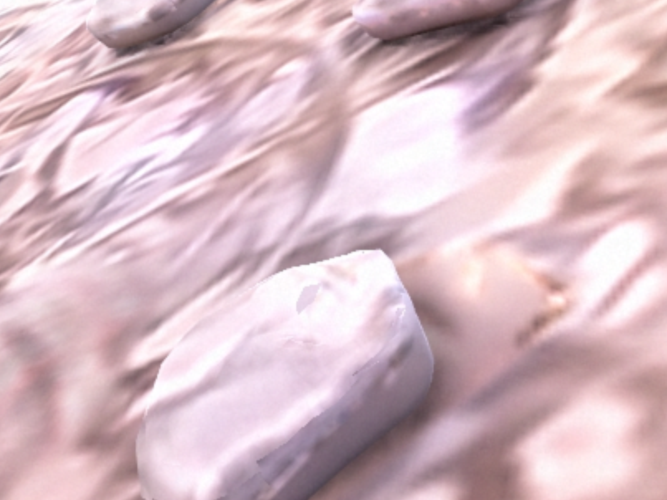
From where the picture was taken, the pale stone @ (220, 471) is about 16.0 cm away.
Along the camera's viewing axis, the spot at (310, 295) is 17.8 cm out.
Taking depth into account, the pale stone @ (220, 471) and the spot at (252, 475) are 0.5 cm apart.
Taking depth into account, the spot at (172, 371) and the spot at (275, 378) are 2.3 cm apart.
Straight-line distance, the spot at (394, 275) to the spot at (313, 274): 1.6 cm.
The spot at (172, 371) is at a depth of 17.9 cm.
